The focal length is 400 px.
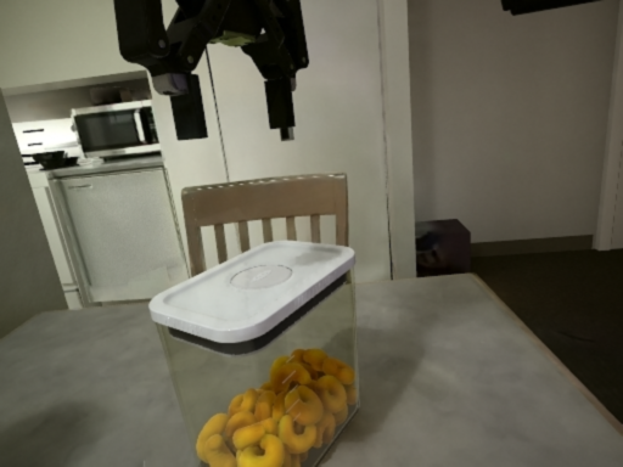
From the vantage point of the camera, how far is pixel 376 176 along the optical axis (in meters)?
1.98

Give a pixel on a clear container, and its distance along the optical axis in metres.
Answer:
[298,408], 0.293 metres

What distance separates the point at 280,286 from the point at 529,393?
275 mm

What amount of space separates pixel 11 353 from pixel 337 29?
1.74m

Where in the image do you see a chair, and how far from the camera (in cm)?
(262, 193), 100.5 cm

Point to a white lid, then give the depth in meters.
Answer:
[239,313], 0.261 meters

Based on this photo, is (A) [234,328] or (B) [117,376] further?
(B) [117,376]

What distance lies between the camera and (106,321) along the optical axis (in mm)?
633

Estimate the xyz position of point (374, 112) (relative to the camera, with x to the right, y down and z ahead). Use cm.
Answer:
(29.7, -57.5, 189.2)

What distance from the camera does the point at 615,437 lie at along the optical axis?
32.7 cm

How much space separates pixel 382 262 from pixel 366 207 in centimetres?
31.0

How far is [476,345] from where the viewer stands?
0.47 meters

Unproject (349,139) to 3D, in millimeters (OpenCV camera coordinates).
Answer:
(186, -458, 1938)

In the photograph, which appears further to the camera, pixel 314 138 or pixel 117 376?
pixel 314 138

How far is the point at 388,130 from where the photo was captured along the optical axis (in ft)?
6.28

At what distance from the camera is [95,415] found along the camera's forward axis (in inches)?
16.58

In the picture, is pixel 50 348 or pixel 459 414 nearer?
pixel 459 414

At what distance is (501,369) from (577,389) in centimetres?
6.7

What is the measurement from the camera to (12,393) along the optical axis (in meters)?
0.47

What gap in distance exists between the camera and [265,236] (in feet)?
3.34
